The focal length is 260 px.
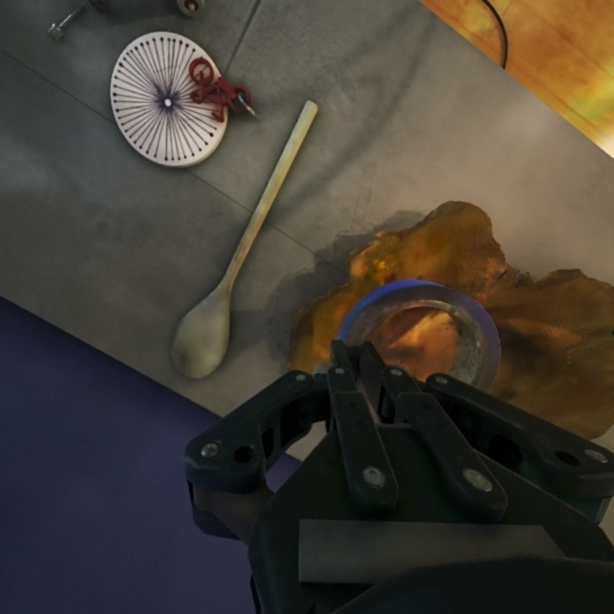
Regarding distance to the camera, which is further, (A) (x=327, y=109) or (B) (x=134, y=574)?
(A) (x=327, y=109)

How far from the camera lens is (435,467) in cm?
7.2

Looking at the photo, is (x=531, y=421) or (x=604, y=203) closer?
(x=531, y=421)

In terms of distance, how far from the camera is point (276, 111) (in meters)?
0.238

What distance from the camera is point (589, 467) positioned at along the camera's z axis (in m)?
0.073

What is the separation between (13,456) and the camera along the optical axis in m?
0.190

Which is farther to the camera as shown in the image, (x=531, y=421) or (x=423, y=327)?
(x=423, y=327)

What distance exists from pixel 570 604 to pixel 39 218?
0.402 metres

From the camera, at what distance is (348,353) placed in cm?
15.9

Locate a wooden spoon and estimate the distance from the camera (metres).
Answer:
(197,327), 0.283 metres

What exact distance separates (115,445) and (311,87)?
367 mm

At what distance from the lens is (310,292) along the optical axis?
0.903 feet

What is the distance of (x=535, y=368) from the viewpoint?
0.857 feet

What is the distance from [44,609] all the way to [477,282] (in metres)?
0.361

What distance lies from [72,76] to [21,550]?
366 millimetres

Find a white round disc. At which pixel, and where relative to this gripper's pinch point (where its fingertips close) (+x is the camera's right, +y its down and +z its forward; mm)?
[179,136], offset (-144, -186, 70)

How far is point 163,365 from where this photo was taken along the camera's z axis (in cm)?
29.9

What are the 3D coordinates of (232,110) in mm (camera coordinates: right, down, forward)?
(-68, -181, 238)

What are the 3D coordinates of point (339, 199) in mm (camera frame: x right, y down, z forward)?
(31, -106, 253)
